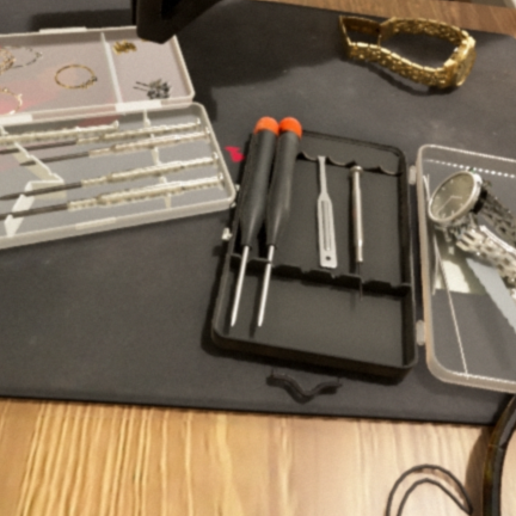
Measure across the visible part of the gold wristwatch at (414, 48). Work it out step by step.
Real size ≈ 8.0 cm
Endpoints: (338, 30), (472, 63)
Apparent size = √((472 - 338)² + (63 - 30)²) = 138 px
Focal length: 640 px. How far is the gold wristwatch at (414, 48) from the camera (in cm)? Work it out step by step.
Distance = focal length × real size / apparent size = 640 × 8.0 / 138 = 37.1 cm
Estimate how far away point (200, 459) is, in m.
0.204
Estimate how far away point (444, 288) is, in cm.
26.1
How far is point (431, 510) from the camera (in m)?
0.204
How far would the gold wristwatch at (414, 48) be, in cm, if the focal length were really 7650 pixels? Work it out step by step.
Distance = focal length × real size / apparent size = 7650 × 8.0 / 138 = 443.5 cm
